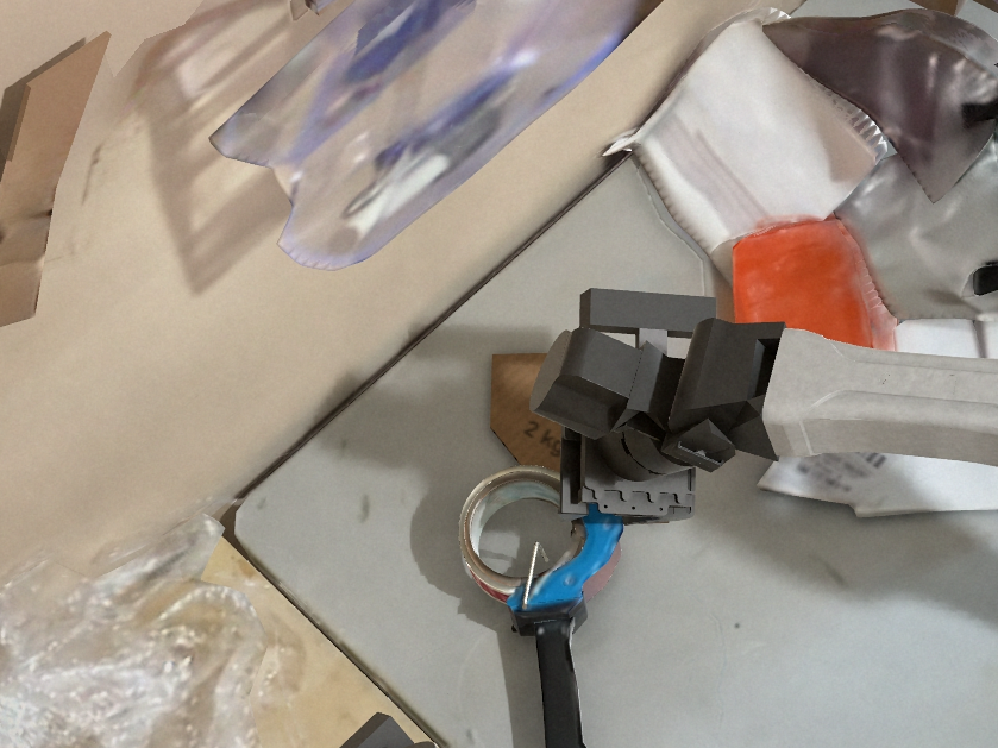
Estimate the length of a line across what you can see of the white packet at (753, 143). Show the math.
Physical size: about 16.2 cm
Edge pixels: (674, 220), (818, 82)
Size in the image = sqrt((818 - 674)^2 + (220 - 82)^2) = 199 px
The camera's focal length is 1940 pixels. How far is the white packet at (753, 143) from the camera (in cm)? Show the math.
Distance = focal length * physical size / size in the image = 1940 * 16.2 / 199 = 157.9 cm
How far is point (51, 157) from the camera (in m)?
1.056
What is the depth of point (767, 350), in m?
1.179
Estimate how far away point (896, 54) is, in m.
1.582
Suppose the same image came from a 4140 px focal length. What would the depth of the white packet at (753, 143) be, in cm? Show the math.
Distance = focal length * physical size / size in the image = 4140 * 16.2 / 199 = 337.0 cm
